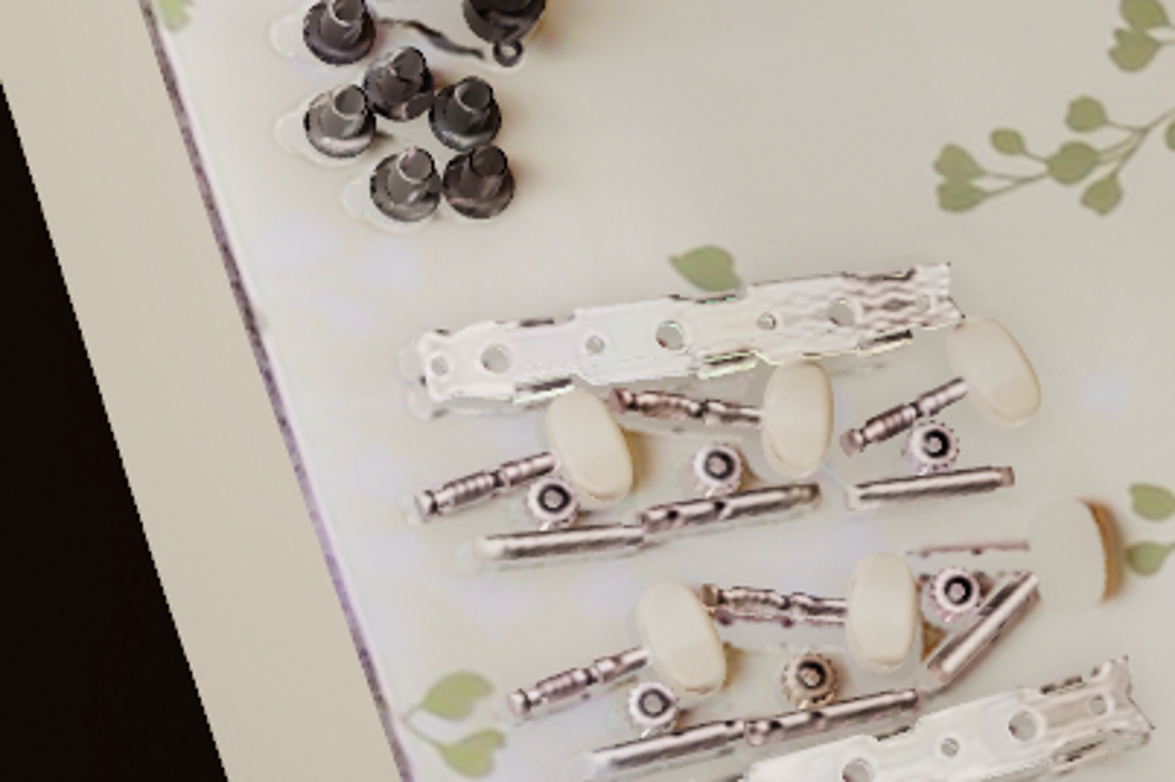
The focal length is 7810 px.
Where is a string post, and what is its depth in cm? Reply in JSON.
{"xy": [899, 494], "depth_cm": 152.1}
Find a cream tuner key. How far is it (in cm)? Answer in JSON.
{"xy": [1004, 372], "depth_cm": 153.3}
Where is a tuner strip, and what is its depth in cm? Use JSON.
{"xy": [914, 754], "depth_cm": 150.1}
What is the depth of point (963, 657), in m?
1.510
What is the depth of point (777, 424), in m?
1.521
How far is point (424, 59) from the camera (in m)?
1.533
